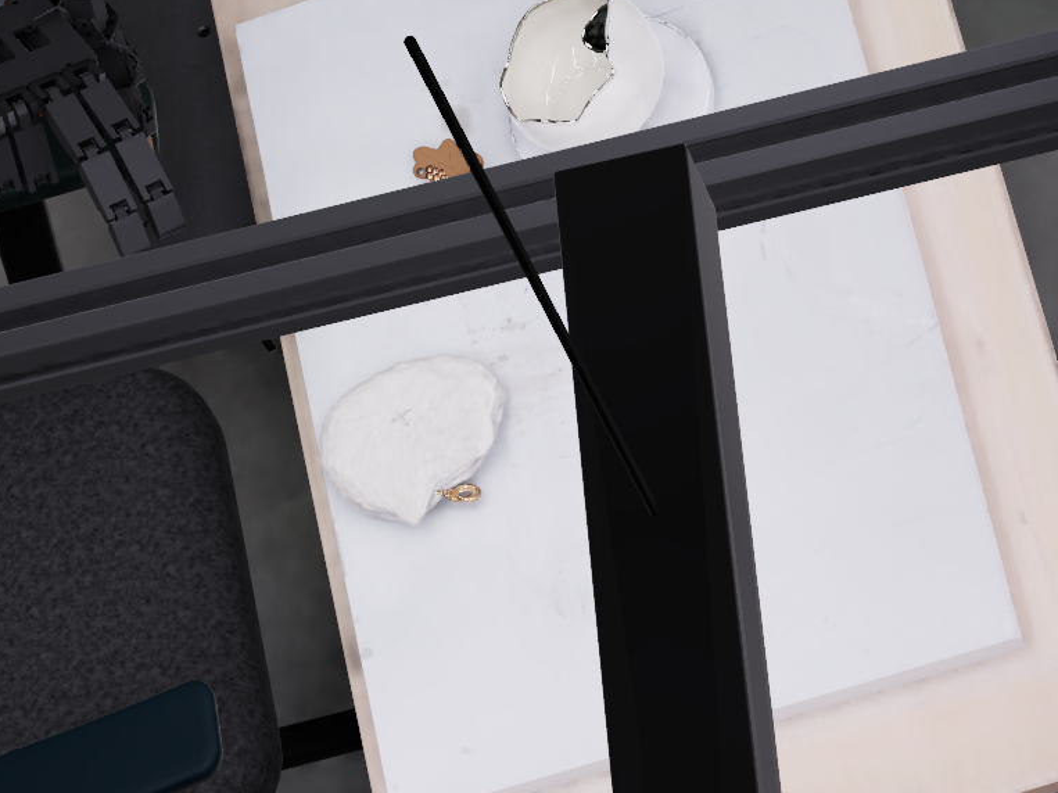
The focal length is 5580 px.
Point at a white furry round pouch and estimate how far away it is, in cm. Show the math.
Location: (434, 409)
Opposite edges: (385, 518), (429, 356)
Size in pixels = √((429 − 385)² + (518 − 356)²) = 168 px
Physical size ≈ 14.1 cm
Depth = focal length × physical size ÷ size in pixels = 5580 × 14.1 ÷ 168 = 468.3 cm
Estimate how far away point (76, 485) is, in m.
4.77
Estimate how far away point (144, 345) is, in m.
2.63
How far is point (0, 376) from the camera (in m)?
2.64
